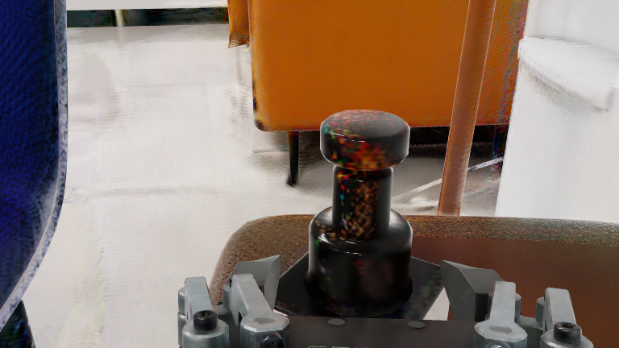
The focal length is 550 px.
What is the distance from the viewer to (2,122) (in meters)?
0.387

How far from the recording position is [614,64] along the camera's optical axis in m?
0.652

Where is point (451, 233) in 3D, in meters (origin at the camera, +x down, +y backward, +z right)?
(0.041, -0.383, 0.099)

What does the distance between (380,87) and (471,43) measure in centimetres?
62.9

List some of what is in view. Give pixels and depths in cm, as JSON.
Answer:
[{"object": "wooden coat stand", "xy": [483, 21], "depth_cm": 66.5}]

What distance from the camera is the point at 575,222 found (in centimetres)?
40.1

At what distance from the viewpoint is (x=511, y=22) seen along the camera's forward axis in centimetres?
126.7

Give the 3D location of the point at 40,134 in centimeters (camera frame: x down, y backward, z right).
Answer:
(-2.8, -39.5, -19.3)

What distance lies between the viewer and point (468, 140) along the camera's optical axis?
2.429 feet

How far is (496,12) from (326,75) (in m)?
0.411

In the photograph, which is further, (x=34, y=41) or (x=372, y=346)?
(x=34, y=41)

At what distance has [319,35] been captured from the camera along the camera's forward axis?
48.87 inches

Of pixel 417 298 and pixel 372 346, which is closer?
pixel 372 346

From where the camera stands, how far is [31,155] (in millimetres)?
400

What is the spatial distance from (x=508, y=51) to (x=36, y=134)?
1.151m

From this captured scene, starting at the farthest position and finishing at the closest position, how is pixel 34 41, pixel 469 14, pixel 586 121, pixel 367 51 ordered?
pixel 367 51 → pixel 469 14 → pixel 586 121 → pixel 34 41

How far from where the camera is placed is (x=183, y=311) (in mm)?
161

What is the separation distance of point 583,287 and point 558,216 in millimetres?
397
